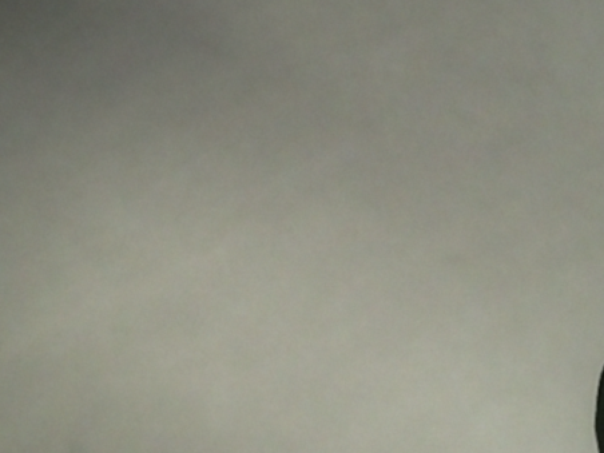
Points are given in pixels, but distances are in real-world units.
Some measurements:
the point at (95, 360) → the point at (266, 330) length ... 0.029 m
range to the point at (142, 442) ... 0.197 m
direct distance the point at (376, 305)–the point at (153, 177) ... 0.046 m
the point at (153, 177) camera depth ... 0.215 m
